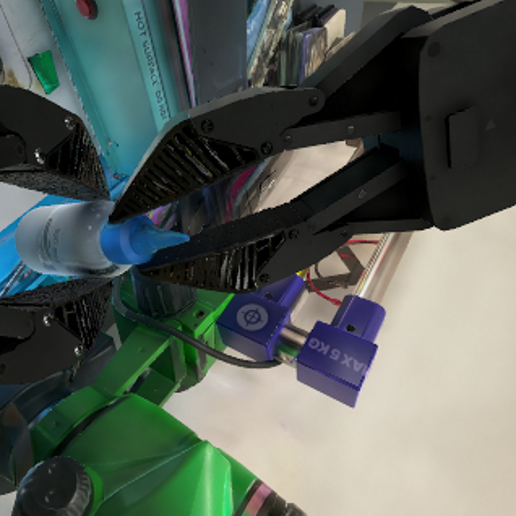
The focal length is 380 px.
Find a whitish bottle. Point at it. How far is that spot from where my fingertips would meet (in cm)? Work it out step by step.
Where the fingertips would meet: pixel (101, 238), depth: about 20.0 cm
Whitish bottle: pixel (38, 231), depth: about 19.0 cm
Forward = object depth - fingertip depth = 19.0 - 20.0 = -1.0 cm
Right of the fingertips: about -3.0 cm
Down from the fingertips: about -0.3 cm
Total distance = sqrt(forward^2 + right^2 + down^2) = sqrt((-1.0)^2 + (-3.0)^2 + (-0.3)^2) = 3.2 cm
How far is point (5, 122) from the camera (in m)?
0.109
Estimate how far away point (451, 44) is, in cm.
12.9
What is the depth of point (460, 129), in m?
0.140
